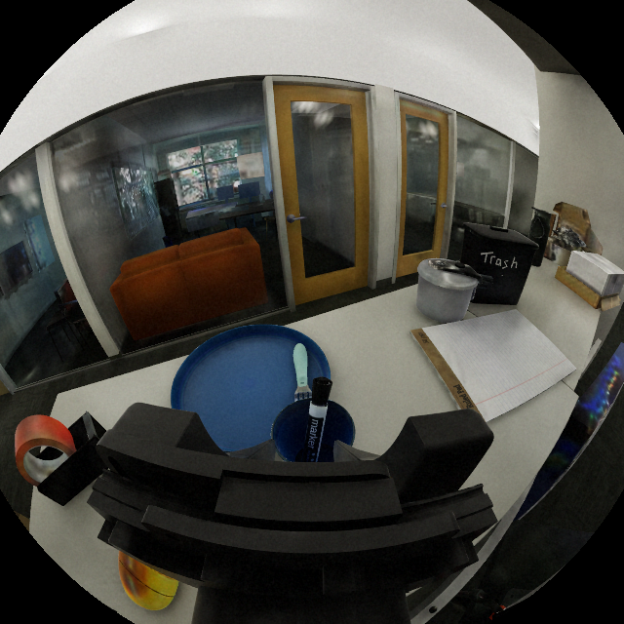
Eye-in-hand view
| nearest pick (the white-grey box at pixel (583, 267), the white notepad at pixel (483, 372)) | white notepad |
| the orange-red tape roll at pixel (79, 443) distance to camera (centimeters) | 21.1 |
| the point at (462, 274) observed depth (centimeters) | 40.9 |
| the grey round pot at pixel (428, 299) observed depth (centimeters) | 43.8 |
